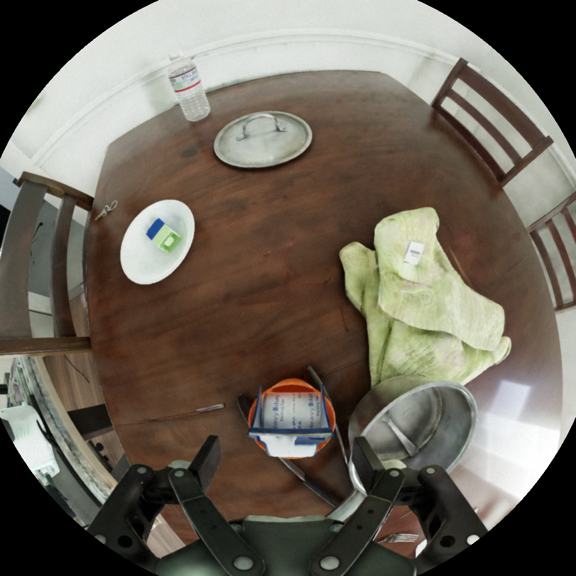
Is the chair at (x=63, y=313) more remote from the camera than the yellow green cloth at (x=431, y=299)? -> yep
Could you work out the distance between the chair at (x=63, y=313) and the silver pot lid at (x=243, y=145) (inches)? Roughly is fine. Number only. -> 18
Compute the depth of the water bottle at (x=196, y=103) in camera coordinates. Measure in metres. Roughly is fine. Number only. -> 0.33
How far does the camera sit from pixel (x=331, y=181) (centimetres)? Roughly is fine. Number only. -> 32
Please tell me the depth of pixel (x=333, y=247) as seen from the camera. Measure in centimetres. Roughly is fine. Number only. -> 29
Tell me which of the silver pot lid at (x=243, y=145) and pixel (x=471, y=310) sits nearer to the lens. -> pixel (x=471, y=310)
